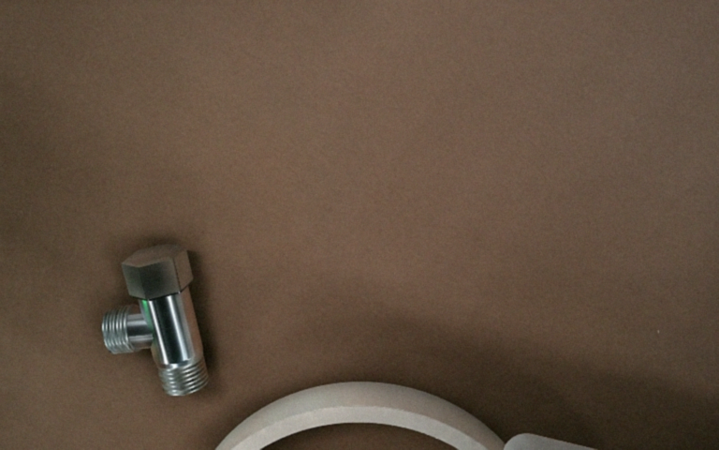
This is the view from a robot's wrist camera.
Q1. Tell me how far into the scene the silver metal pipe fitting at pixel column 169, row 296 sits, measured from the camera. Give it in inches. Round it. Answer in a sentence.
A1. The silver metal pipe fitting at pixel column 169, row 296 sits 13 inches from the camera.

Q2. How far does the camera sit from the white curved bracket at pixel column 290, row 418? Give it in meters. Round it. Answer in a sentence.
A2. Looking through the camera, the white curved bracket at pixel column 290, row 418 is about 0.34 meters away.

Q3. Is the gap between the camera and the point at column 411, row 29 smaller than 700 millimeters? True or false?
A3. true

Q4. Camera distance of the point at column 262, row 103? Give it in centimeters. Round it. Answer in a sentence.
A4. Looking through the camera, the point at column 262, row 103 is about 34 centimeters away.

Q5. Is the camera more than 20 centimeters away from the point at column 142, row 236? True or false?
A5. true

